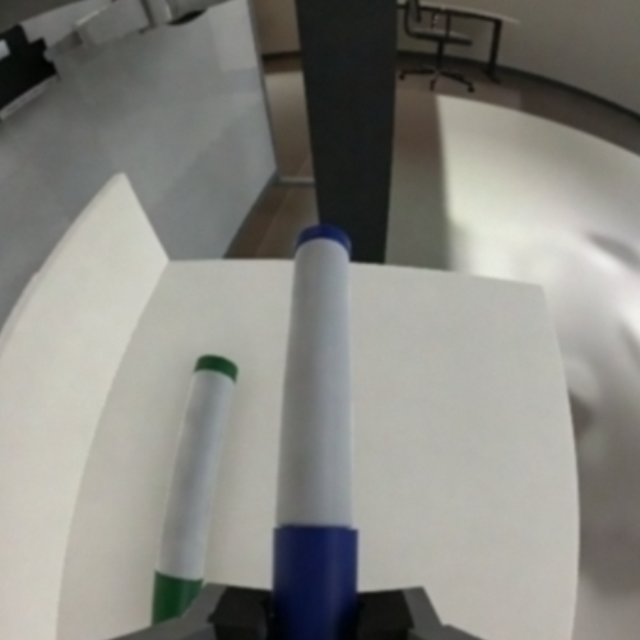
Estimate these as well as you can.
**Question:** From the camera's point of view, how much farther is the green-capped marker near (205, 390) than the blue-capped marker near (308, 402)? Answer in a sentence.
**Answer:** The extra depth of the green-capped marker near (205, 390) over the blue-capped marker near (308, 402) is 5.4 cm.

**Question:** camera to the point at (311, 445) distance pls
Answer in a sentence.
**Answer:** The point at (311, 445) lies at roughly 6.9 cm from the camera.

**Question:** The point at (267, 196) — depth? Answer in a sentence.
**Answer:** Looking through the camera, the point at (267, 196) is about 141.1 cm away.

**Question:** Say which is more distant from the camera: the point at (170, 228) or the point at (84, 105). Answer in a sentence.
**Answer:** As for the point at (170, 228) and the point at (84, 105), the farther away is the point at (170, 228).

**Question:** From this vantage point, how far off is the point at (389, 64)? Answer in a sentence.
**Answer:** Seen from the camera, the point at (389, 64) lies at a depth of 41.8 cm.

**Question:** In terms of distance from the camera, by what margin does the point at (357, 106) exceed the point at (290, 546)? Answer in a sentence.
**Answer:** Relative to the camera, the point at (357, 106) is deeper than the point at (290, 546) by 43.0 cm.

